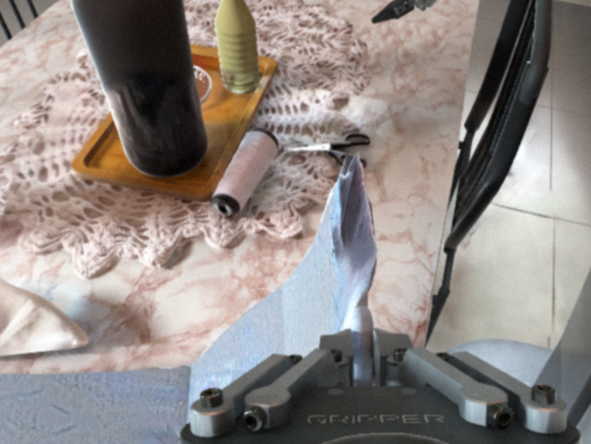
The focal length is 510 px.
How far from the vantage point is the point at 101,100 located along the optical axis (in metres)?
0.840

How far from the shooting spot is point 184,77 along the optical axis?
625 millimetres

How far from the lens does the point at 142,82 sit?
596 mm

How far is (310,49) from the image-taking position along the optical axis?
0.939m

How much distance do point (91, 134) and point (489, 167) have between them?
1.932ft

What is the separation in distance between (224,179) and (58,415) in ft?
1.070

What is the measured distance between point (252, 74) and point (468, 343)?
76.3 cm

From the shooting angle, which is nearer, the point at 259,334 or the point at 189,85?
the point at 259,334

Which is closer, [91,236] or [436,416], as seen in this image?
[436,416]

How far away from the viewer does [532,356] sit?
1.090 m

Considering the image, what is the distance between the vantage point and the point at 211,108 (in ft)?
2.693

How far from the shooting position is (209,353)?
51.8 centimetres

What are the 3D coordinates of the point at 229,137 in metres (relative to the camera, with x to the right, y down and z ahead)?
(-0.097, -0.125, 0.778)

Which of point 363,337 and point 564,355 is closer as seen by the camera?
point 363,337

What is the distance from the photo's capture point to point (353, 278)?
28.3cm

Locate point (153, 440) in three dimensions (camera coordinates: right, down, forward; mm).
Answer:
(-137, 212, 497)

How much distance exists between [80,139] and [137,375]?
39.9cm
